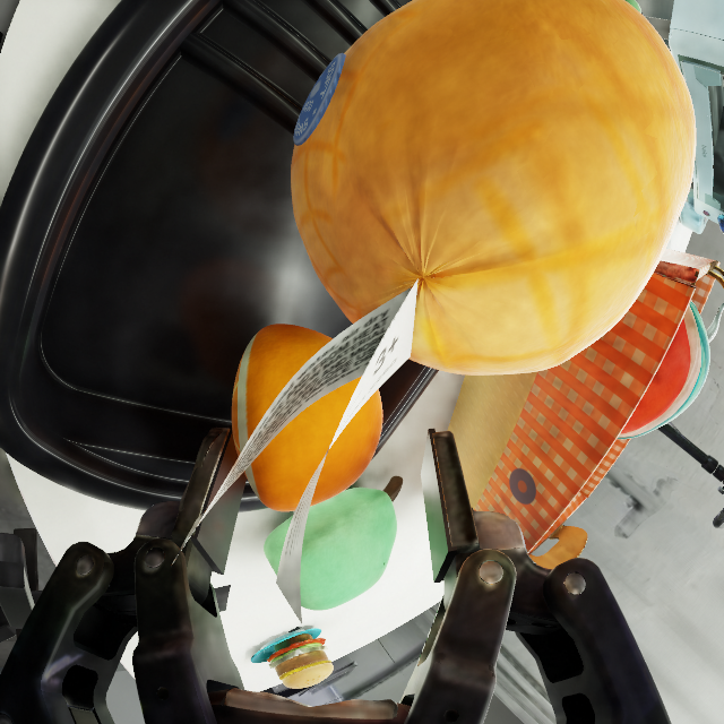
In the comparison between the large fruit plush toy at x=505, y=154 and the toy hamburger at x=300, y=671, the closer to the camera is the large fruit plush toy.
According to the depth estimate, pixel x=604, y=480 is 1116 mm from the camera.
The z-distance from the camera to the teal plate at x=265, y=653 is 348 mm.
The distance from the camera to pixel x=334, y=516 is 180 mm.
